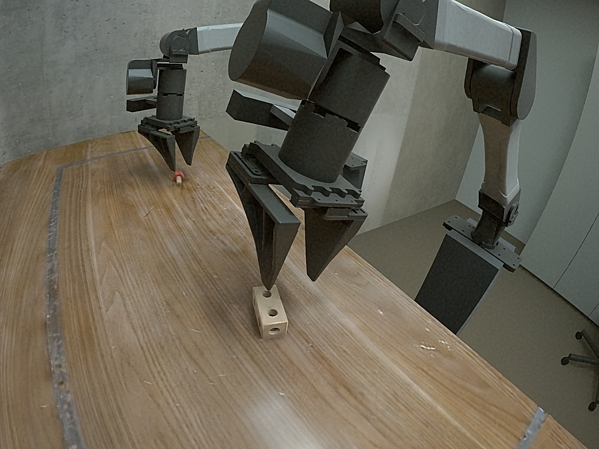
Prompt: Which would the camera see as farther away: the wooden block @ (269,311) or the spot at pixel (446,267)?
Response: The spot at pixel (446,267).

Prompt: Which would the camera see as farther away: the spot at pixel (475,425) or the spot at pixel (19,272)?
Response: The spot at pixel (19,272).

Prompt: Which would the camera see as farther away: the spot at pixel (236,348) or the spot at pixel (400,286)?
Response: The spot at pixel (400,286).

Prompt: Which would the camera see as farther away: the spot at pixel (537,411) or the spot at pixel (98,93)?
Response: The spot at pixel (98,93).

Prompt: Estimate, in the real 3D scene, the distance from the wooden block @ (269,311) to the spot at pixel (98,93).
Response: About 96.2 centimetres.

